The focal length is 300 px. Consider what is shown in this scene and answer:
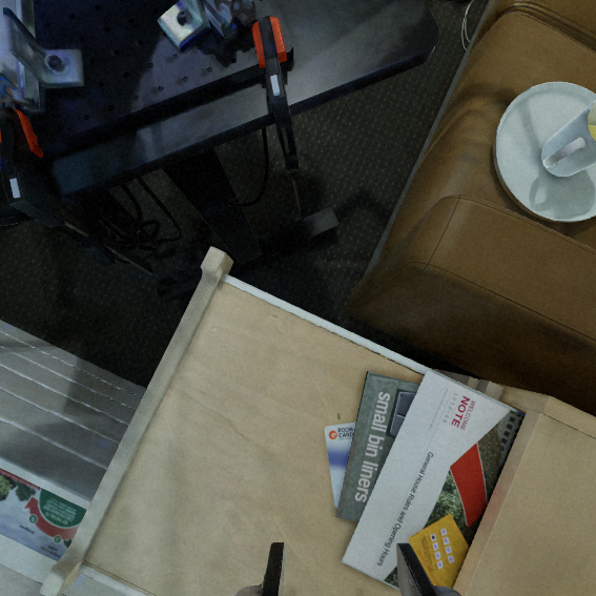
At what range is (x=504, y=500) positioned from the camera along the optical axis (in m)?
0.27

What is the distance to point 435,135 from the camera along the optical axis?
713 millimetres

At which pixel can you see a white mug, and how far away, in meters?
(569, 157), 0.512 meters

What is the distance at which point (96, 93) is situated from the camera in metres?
0.32

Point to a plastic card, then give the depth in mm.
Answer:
[340,446], 312 mm

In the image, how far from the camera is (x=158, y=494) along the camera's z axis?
0.31m

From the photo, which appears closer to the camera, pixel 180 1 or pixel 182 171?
pixel 180 1

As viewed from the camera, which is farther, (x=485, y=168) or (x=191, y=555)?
(x=485, y=168)

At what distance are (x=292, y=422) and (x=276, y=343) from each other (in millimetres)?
87

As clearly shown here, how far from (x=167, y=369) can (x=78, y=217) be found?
0.635 ft

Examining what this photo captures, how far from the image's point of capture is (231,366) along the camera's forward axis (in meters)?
0.33

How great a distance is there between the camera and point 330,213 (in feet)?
3.29

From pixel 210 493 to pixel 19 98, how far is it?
422 millimetres

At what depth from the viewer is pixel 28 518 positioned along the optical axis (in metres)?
0.40

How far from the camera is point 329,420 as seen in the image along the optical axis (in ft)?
1.04

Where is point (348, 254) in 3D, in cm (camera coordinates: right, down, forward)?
(18.3, -14.1, 105.8)

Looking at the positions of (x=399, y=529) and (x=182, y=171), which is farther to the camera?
(x=182, y=171)

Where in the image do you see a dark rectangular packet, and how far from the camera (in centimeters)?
(379, 407), 31.4 centimeters

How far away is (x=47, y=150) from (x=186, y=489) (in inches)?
14.43

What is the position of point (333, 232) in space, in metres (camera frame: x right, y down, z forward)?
(0.132, -0.219, 1.071)
